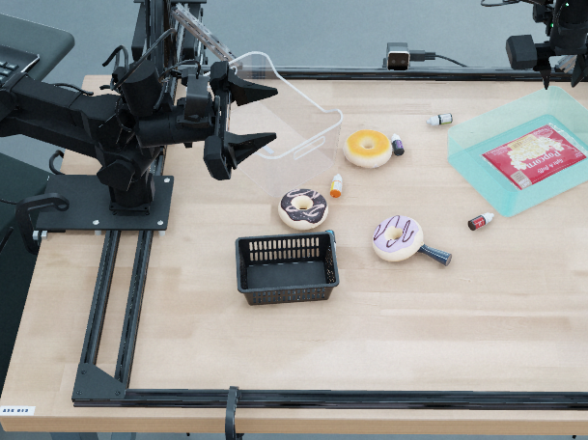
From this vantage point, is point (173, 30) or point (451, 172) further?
point (451, 172)

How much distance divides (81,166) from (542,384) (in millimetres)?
866

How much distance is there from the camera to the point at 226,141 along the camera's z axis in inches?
55.69

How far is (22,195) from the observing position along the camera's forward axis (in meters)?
2.30

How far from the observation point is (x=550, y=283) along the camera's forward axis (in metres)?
1.56

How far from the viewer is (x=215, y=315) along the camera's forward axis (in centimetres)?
152.5

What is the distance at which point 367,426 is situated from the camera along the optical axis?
141.3 centimetres

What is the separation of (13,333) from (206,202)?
944 mm

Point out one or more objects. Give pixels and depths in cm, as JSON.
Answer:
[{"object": "chocolate donut", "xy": [316, 217], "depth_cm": 162.5}, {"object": "popcorn packet", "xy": [536, 154], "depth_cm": 173.1}, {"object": "lilac donut", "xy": [403, 251], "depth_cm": 156.0}, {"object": "black basket", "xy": [272, 282], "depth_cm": 156.6}, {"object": "orange-topped donut", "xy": [363, 141], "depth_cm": 175.2}]

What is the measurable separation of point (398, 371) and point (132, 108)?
21.39 inches

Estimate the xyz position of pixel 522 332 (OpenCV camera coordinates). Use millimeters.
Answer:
(346, 170, 1494)

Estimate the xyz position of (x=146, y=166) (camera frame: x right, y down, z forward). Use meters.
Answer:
(-0.228, -0.083, 1.547)

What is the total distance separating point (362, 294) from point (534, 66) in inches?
18.12

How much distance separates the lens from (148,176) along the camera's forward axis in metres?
1.61

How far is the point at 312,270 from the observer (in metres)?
1.58

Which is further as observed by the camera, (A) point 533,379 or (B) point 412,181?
(B) point 412,181

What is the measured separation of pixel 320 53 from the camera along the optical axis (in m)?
3.41

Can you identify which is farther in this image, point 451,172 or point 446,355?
point 451,172
